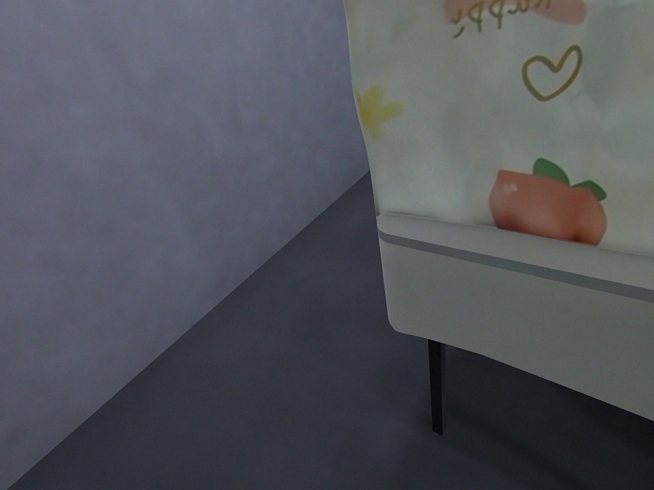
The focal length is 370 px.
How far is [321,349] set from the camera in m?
1.35

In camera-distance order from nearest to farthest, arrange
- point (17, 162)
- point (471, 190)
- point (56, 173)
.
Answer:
1. point (471, 190)
2. point (17, 162)
3. point (56, 173)

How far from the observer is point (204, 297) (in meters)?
1.61

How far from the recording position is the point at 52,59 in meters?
1.02

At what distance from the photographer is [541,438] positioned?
97.6 cm

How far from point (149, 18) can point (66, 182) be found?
596 mm

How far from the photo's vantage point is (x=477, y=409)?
1069 millimetres

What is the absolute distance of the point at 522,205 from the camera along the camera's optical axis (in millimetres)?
496

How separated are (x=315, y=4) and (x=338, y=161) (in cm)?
80.0

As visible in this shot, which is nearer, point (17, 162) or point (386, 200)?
point (386, 200)

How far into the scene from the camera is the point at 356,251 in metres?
1.80

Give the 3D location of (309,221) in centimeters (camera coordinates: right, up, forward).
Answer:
(-10.1, 13.7, 210.4)

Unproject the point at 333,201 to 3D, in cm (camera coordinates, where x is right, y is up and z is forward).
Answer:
(4.1, 26.9, 225.9)

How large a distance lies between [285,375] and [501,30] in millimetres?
1179

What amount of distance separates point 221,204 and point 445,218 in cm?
120.1

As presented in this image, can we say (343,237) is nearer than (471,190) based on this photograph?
No

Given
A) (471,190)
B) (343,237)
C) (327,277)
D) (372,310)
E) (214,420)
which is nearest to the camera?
(471,190)

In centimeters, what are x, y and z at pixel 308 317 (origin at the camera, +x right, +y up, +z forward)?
(-7.4, -29.7, 150.2)

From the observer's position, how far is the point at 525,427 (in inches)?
39.64

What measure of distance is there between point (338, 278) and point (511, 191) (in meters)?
1.21

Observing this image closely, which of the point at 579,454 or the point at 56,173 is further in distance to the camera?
the point at 56,173

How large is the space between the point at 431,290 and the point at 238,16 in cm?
137.3

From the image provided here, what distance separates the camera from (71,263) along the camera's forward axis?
3.808 feet
